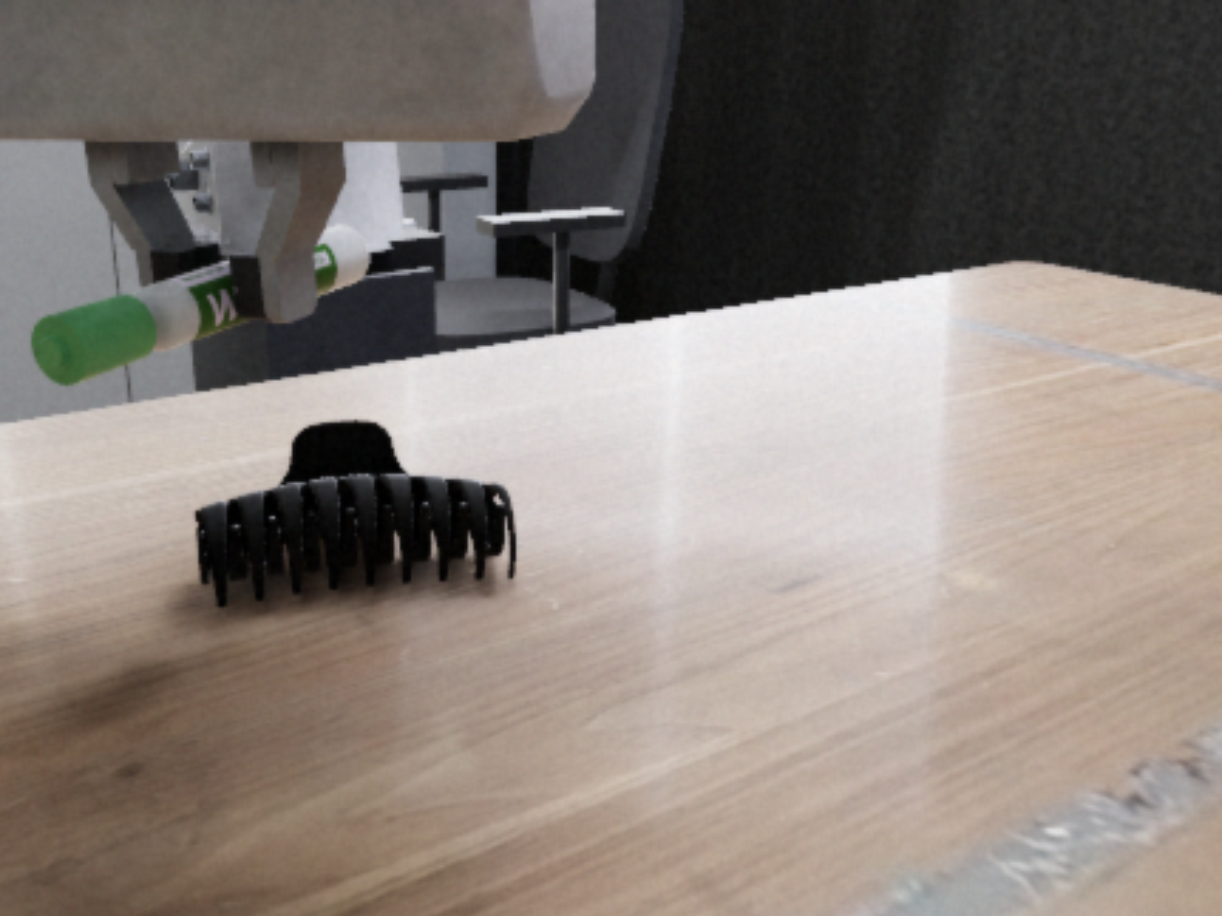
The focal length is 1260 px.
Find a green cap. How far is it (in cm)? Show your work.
Position in the image: (63, 353)
Opposite edges: (34, 358), (155, 321)
Span in pixels = √((155 − 34)² + (358 − 321)²) = 127 px
Real span ≈ 3.0 cm
Depth = focal length × real span ÷ span in pixels = 1260 × 3.0 ÷ 127 = 29.8 cm
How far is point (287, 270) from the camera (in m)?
0.324
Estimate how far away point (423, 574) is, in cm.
43.1
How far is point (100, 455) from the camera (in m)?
0.545
